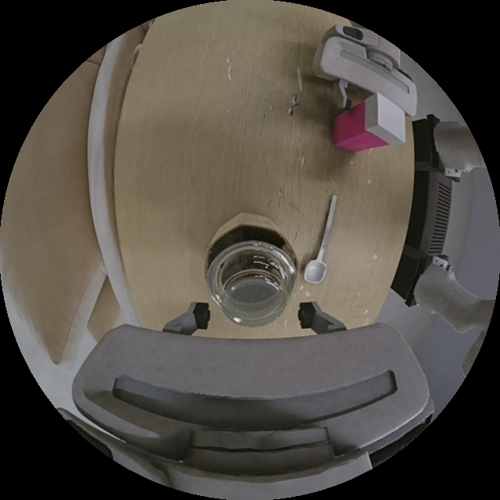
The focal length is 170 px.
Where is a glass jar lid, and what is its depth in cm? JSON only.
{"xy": [255, 289], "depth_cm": 14.4}
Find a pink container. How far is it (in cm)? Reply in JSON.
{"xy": [351, 130], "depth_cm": 18.6}
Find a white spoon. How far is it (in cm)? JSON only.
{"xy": [312, 271], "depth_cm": 33.4}
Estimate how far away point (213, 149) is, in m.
0.253
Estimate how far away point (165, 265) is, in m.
0.323
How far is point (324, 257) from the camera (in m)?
0.327
